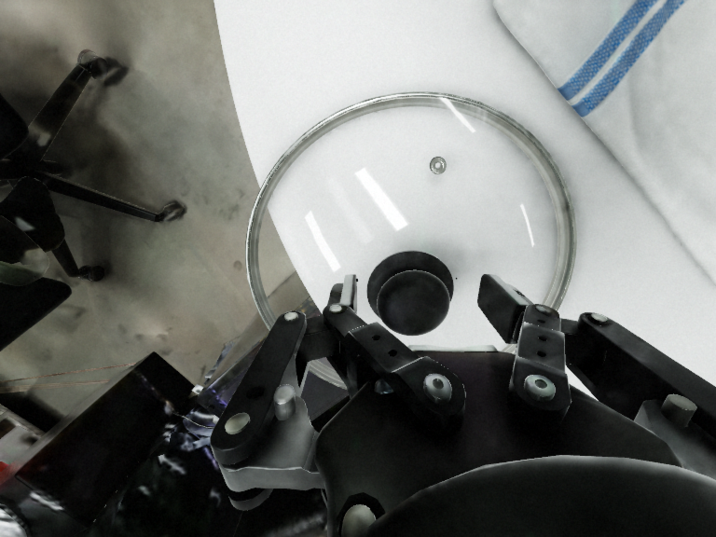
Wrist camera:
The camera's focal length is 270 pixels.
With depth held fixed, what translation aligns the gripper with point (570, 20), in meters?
right by 0.081 m and up by 0.142 m
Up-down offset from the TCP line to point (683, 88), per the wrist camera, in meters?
up by 0.111 m
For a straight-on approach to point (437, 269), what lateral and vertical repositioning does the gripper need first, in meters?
right by 0.017 m and up by 0.004 m
